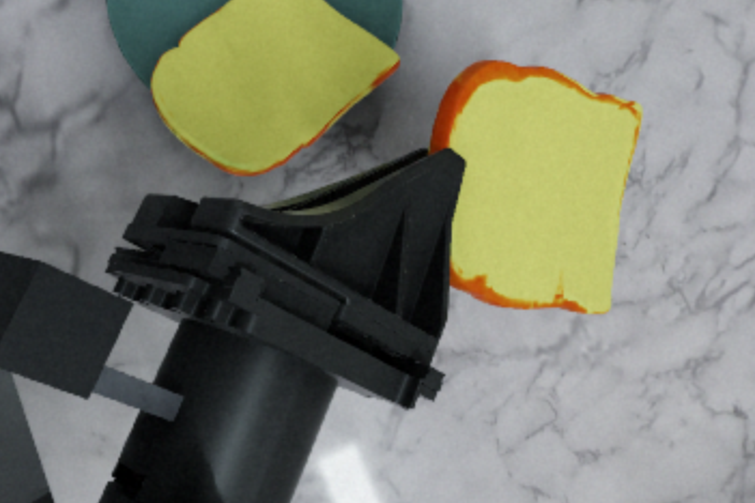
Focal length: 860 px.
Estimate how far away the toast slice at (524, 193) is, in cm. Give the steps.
Physical span ≈ 10.4 cm
Opposite edges: (505, 306), (546, 66)
Span in pixels = √((546 − 505)² + (306 − 66)²) = 243 px
Depth = focal length × physical span / span in pixels = 860 × 10.4 / 243 = 36.8 cm
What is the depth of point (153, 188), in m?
0.527
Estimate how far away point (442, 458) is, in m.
0.535
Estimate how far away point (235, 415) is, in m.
0.258
